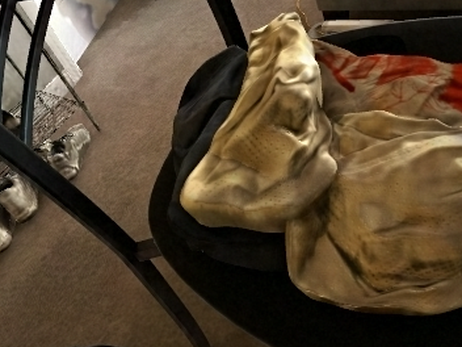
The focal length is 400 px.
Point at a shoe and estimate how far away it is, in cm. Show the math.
Location: (75, 139)
Opposite edges: (61, 136), (81, 166)
Apparent size = √((81 - 61)² + (166 - 136)²) = 36 px
Real size ≈ 13.1 cm
Distance from the camera = focal length · real size / apparent size = 400 · 13.1 / 36 = 145.6 cm
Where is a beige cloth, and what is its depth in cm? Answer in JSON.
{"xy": [404, 201], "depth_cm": 29.2}
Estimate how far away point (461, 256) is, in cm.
28.2
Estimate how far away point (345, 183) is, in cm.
31.0
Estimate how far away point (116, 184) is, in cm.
134.4
